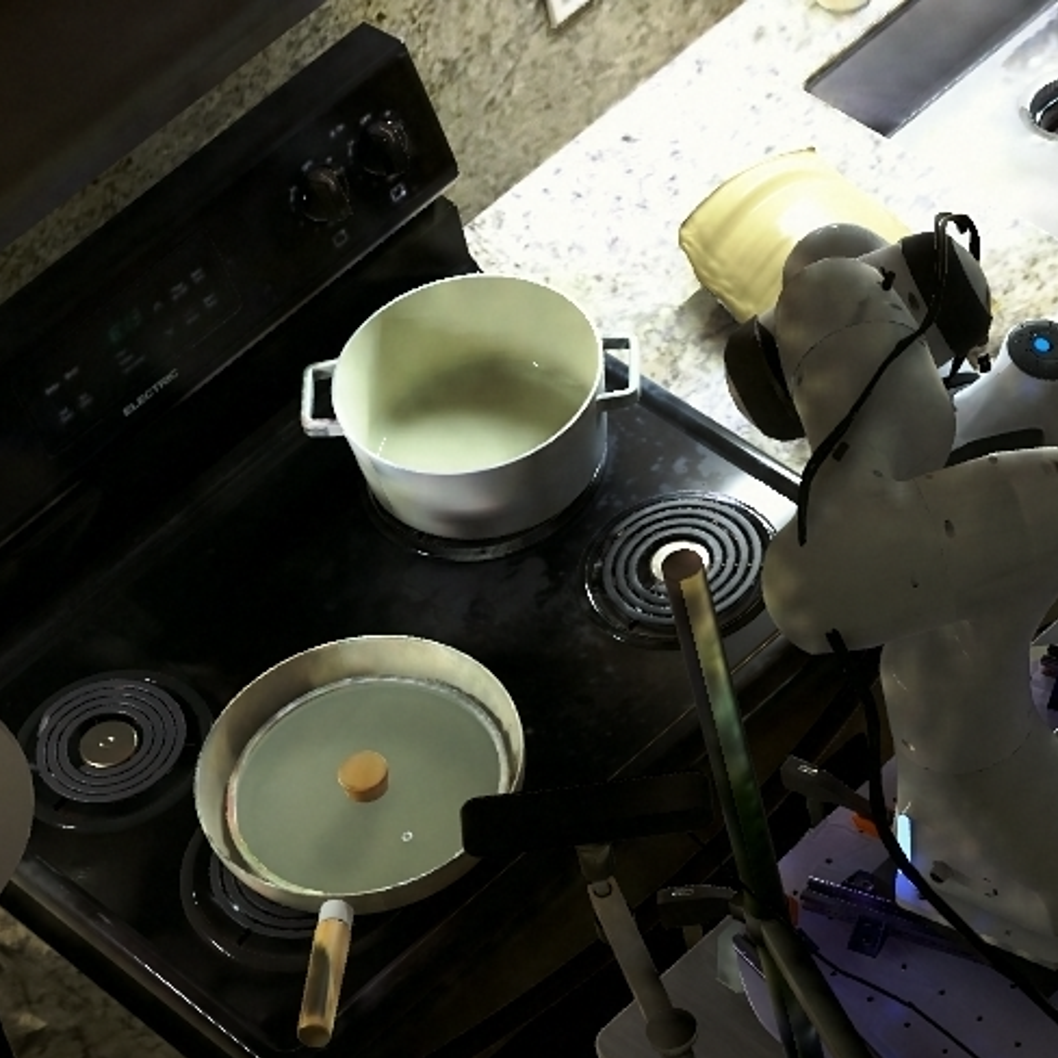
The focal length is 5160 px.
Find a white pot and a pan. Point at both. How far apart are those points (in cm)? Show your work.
White pot: pixel (415, 402), depth: about 475.0 cm
Pan: pixel (237, 733), depth: about 450.8 cm
Difference in the image plane: about 34.2 cm
Depth difference = 475.0 - 450.8 = 24.2 cm
Straight-line distance = sqrt(difference in the image plane^2 + depth difference^2) = sqrt(34.2^2 + 24.2^2) = 41.9 cm
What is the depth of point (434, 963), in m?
4.346
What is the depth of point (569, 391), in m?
4.721
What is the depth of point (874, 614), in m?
3.748
